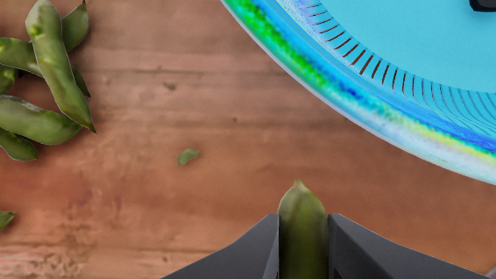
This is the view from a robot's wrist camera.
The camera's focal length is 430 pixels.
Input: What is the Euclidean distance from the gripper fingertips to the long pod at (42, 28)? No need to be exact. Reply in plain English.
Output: The gap between the jaw tips and the long pod at (42, 28) is about 6 inches.
